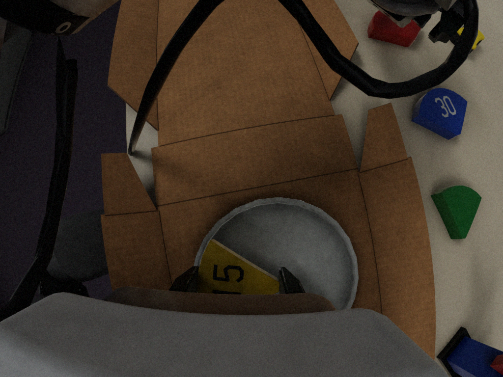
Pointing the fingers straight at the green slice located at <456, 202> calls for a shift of 18.3 cm right and 1.9 cm up.
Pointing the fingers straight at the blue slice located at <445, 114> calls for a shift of 18.9 cm right and 8.3 cm up.
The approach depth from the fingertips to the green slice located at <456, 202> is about 3.7 cm.
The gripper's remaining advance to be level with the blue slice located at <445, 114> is 9.0 cm.
